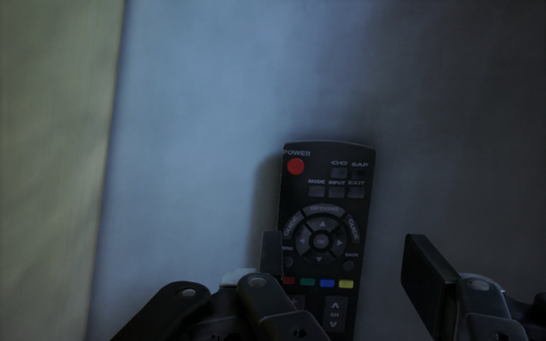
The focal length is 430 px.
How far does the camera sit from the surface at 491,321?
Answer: Roughly 9.6 cm from the viewpoint.
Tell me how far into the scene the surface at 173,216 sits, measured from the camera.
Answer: 24.7 cm.
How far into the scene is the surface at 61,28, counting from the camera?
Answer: Depth: 15.9 cm.
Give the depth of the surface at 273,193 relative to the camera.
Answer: About 24.3 cm from the camera.
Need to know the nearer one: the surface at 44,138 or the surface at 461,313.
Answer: It's the surface at 461,313.
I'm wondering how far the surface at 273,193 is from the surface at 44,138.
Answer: approx 12.0 cm
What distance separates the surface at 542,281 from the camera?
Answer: Approximately 25.6 cm.
